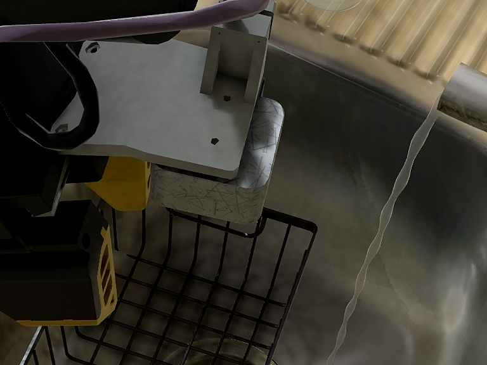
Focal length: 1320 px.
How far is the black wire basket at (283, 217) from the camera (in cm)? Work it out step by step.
Physical size ≈ 10.9 cm
Edges: (188, 215), (188, 352)
Size in the image = 352 - 215 = 137 px
Depth = focal length * physical size / size in the image = 1320 * 10.9 / 137 = 105.0 cm
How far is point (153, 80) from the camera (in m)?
0.47
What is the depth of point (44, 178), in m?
0.46
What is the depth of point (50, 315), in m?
0.51
